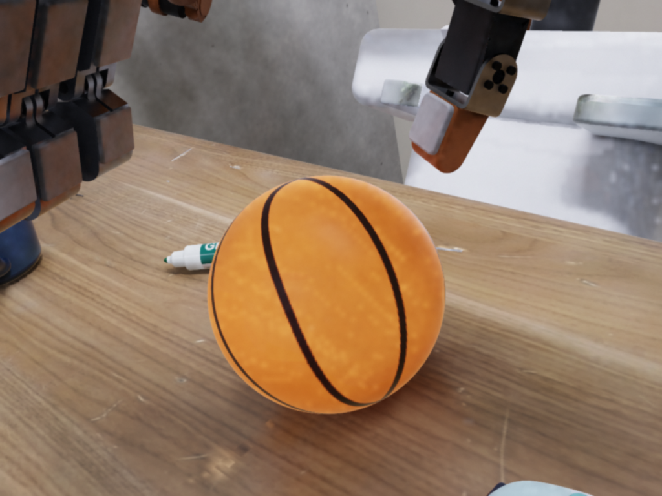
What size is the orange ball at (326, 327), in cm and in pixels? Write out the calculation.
Actual size ≈ 10.8 cm
Opposite edges: (326, 175), (326, 413)
Size in the image = 413 - 175 = 238 px
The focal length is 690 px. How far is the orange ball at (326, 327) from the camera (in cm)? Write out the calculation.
Distance from the camera = focal length × actual size / size in the image = 690 × 10.8 / 238 = 31.3 cm
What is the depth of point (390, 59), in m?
0.90
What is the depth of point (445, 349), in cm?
38.1
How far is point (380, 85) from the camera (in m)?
0.91
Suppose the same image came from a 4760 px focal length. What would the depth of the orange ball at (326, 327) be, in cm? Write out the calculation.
Distance from the camera = focal length × actual size / size in the image = 4760 × 10.8 / 238 = 216.0 cm
